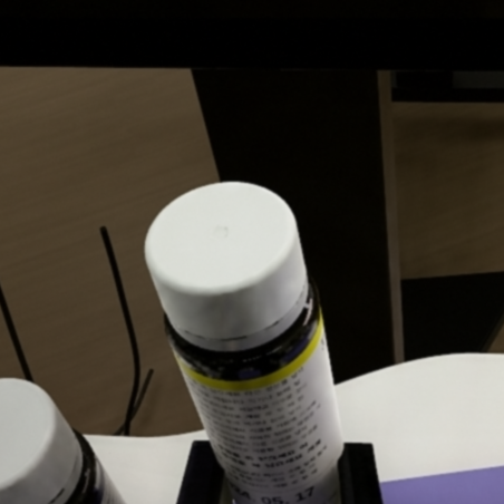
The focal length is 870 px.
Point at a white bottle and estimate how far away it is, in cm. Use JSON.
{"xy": [271, 462], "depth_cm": 14.5}
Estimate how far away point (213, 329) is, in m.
0.119
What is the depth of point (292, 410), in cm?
13.6
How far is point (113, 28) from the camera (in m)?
0.312
